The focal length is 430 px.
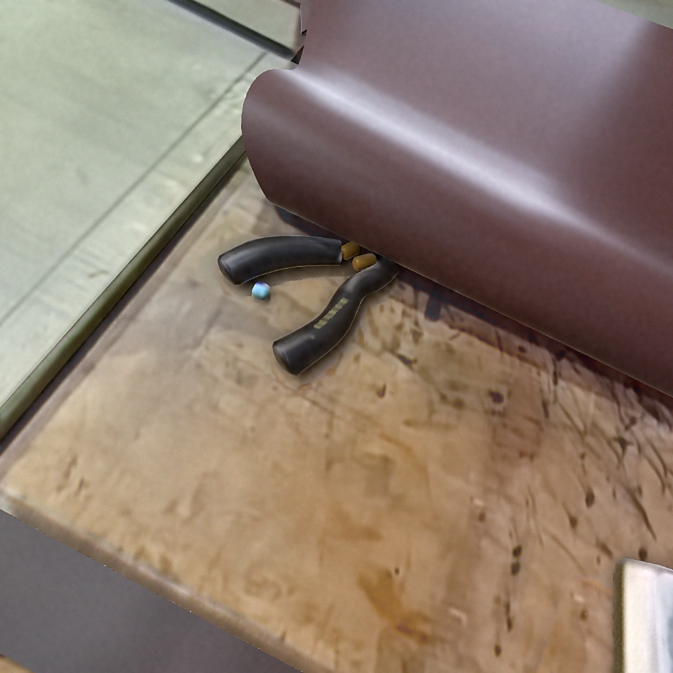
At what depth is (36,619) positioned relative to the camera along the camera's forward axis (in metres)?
0.205

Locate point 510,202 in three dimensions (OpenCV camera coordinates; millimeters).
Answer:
(123, -94, 303)

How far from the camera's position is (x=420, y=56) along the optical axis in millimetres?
429

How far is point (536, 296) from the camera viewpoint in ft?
0.964

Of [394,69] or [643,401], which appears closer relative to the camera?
[643,401]

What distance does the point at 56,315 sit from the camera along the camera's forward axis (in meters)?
0.265

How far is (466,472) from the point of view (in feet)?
0.968

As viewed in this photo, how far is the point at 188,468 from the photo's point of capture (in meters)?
0.266

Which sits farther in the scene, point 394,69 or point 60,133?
point 394,69

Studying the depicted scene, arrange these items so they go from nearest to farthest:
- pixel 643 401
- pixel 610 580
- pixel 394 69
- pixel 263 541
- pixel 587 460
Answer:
pixel 263 541, pixel 610 580, pixel 587 460, pixel 643 401, pixel 394 69

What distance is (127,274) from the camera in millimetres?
293

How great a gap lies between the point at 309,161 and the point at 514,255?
0.493ft

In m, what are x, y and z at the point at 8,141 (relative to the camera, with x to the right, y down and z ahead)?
(-0.236, -0.140, 0.308)

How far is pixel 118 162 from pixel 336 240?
17.1 centimetres

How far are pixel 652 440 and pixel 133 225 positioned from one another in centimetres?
41.6

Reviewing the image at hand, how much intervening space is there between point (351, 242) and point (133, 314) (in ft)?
0.545

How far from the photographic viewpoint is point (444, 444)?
0.300 meters
